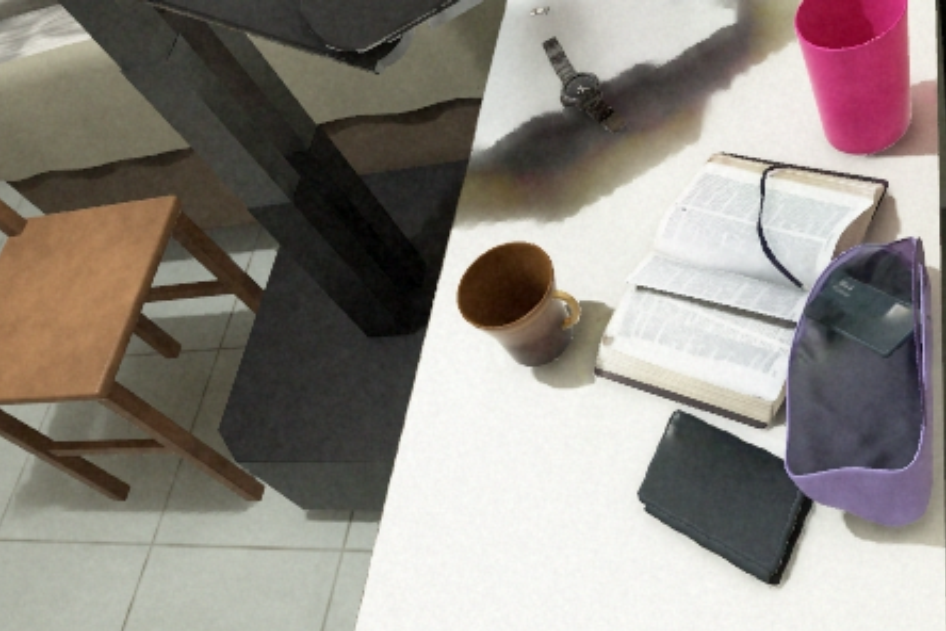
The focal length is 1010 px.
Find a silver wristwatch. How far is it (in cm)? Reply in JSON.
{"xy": [574, 94], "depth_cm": 106.0}
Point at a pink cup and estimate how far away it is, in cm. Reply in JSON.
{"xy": [874, 105], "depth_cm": 83.3}
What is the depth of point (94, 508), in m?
2.135
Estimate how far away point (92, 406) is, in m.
2.295
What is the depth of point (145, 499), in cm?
208.8
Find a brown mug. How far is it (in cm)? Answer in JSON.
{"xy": [529, 301], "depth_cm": 93.9}
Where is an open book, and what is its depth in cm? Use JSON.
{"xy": [665, 342], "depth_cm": 85.2}
